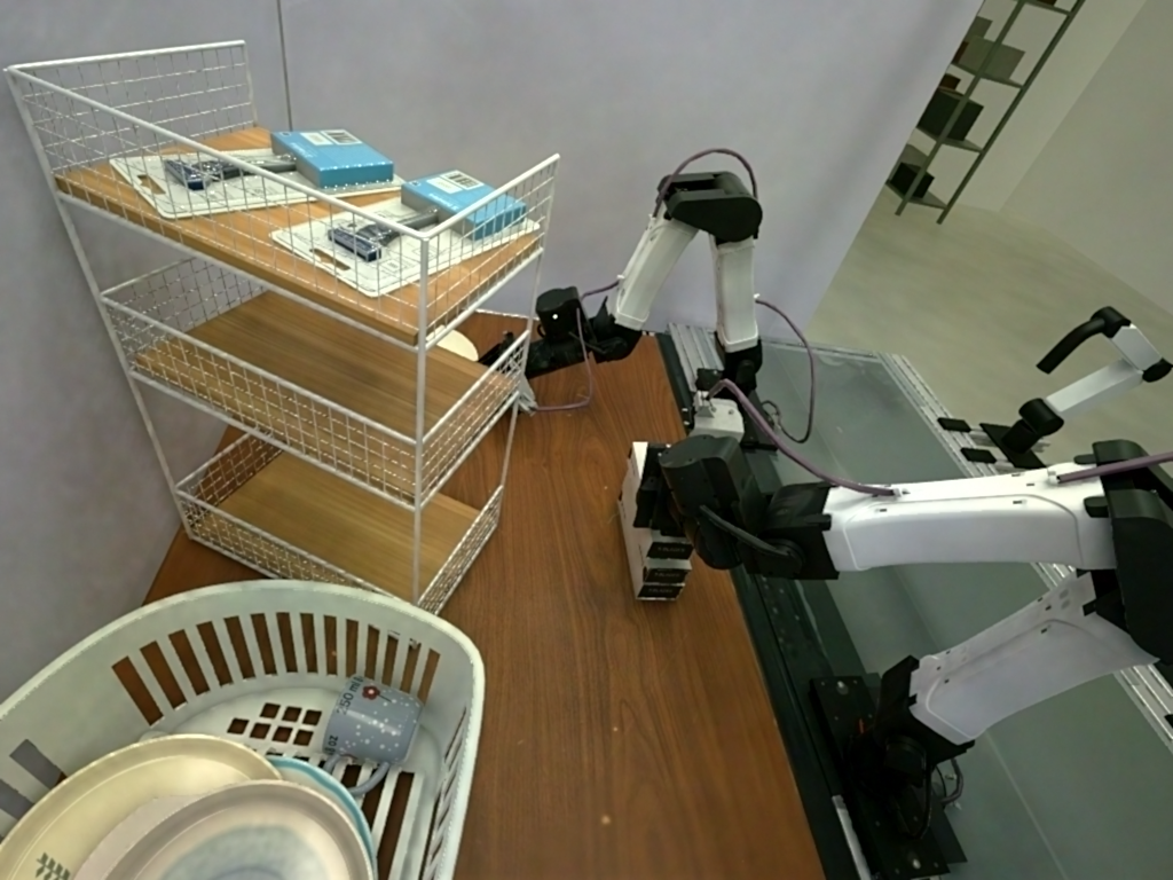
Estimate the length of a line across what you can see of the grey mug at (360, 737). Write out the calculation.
Real span ~ 7.6 cm
Endpoints: (327, 725), (408, 756)
Span in pixels = sqrt((408 - 327)**2 + (756 - 725)**2) = 87 px
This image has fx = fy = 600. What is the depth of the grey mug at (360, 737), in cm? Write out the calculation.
Depth = focal length * real span / span in pixels = 600 * 7.6 / 87 = 52.4 cm
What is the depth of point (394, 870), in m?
0.489
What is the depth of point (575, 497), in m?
0.874
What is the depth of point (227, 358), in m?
0.464
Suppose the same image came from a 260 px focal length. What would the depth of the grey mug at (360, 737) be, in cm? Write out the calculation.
Depth = focal length * real span / span in pixels = 260 * 7.6 / 87 = 22.7 cm
